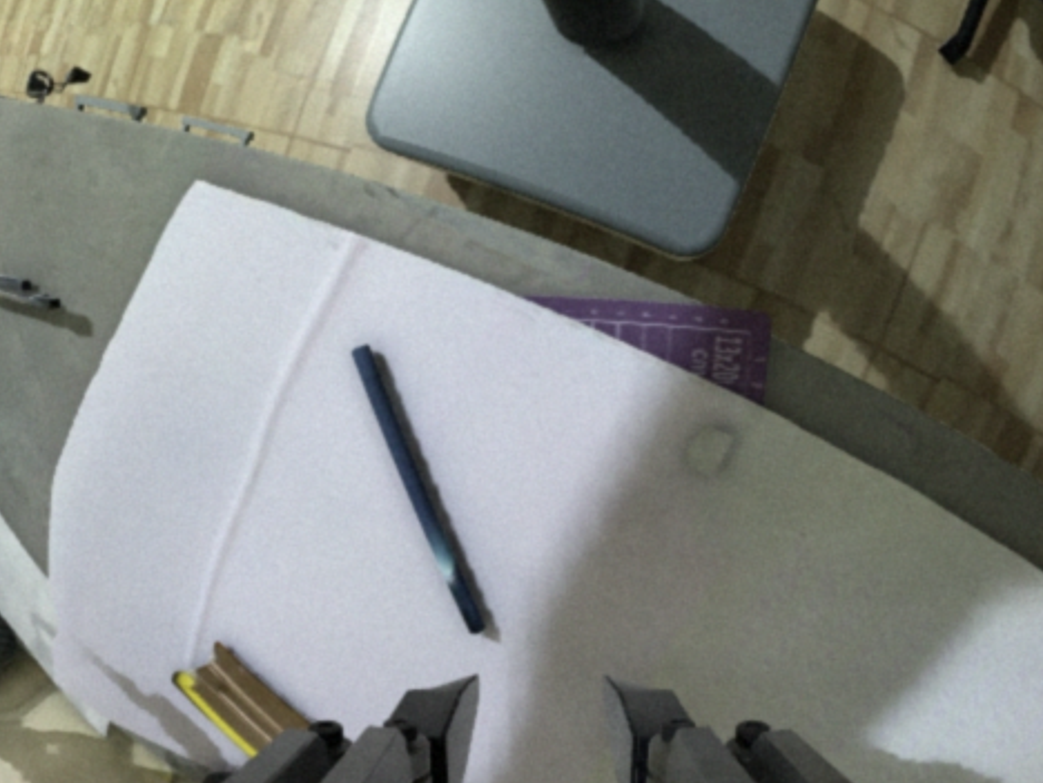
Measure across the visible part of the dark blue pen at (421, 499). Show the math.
Physical span ≈ 13.9 cm
Edge pixels: (358, 348), (477, 633)
Span in the image = √((477 − 358)² + (633 − 348)²) = 309 px
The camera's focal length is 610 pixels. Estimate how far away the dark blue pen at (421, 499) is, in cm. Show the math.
Distance = focal length × physical span ÷ span in the image = 610 × 13.9 ÷ 309 = 27.4 cm
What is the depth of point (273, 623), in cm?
31.3
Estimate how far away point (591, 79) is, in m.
0.735
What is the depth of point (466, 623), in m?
0.274
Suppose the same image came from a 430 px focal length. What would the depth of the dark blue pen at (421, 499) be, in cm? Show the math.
Distance = focal length × physical span ÷ span in the image = 430 × 13.9 ÷ 309 = 19.3 cm
